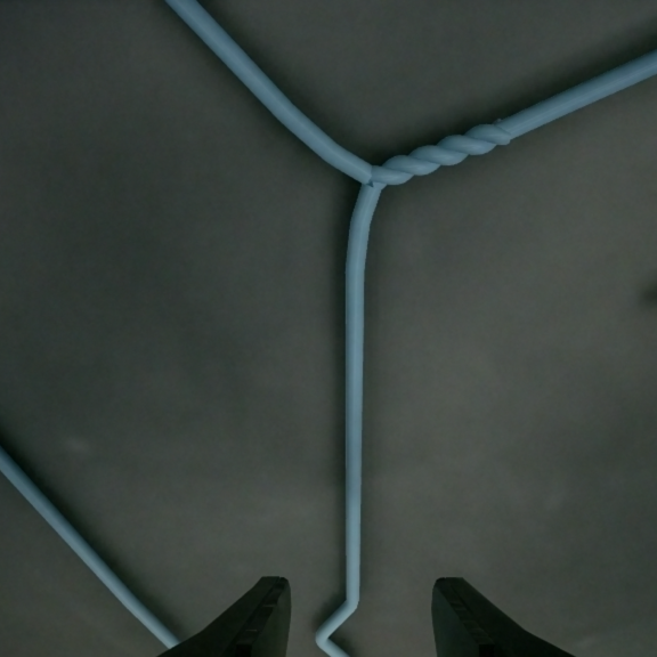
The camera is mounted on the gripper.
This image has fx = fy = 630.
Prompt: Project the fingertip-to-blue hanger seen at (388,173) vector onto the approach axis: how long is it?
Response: 0.030 m

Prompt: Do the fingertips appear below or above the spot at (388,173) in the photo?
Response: Below

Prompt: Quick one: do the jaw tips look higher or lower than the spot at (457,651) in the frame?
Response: Higher

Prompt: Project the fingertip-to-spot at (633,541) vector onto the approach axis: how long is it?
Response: 0.036 m

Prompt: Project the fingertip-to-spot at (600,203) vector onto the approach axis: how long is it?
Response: 0.037 m

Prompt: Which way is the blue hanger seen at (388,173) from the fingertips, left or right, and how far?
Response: Right by 0.005 m

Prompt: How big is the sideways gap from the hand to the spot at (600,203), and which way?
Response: Right by 0.047 m

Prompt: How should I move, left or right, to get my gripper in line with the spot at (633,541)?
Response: Right

